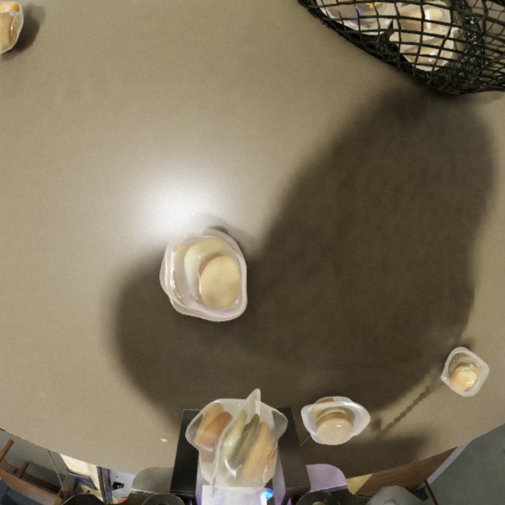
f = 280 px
Robot, how far are your fingertips from the black wire mesh basket at (x=475, y=84)?
(1) 258 millimeters
(2) 181 millimeters
-> 2
